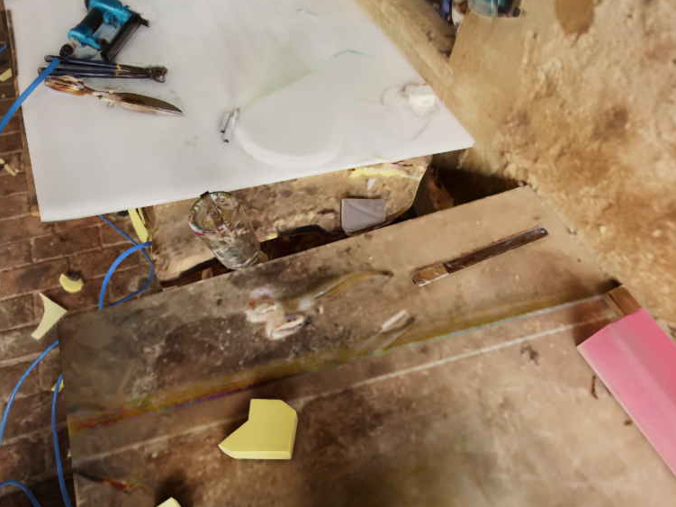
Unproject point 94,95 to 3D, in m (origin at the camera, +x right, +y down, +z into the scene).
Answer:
(-0.476, -0.307, 0.859)

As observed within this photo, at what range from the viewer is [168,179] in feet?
2.610

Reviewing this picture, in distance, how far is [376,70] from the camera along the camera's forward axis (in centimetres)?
112.8

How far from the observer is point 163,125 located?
0.871 m

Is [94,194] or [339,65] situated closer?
[94,194]

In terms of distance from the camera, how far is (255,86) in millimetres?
994

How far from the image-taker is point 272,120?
94.1 centimetres

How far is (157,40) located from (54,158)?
1.371ft

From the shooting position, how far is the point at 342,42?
117.3 cm

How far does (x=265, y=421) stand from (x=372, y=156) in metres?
0.574

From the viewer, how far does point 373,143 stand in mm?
961

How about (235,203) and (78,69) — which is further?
(78,69)

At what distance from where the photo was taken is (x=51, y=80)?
84.8 centimetres

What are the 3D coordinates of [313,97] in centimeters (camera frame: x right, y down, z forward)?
(-5.6, -35.3, 101.2)

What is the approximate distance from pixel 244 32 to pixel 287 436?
965mm

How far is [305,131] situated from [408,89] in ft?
1.078

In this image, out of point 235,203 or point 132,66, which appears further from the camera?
point 132,66
